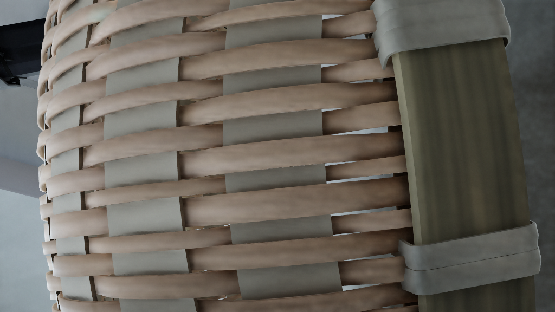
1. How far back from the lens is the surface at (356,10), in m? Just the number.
0.068
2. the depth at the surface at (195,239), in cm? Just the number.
6.5
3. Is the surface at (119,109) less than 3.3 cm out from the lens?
no
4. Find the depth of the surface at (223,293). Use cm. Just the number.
6.5
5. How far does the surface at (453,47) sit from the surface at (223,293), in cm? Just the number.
4.6
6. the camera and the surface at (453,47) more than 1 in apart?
yes
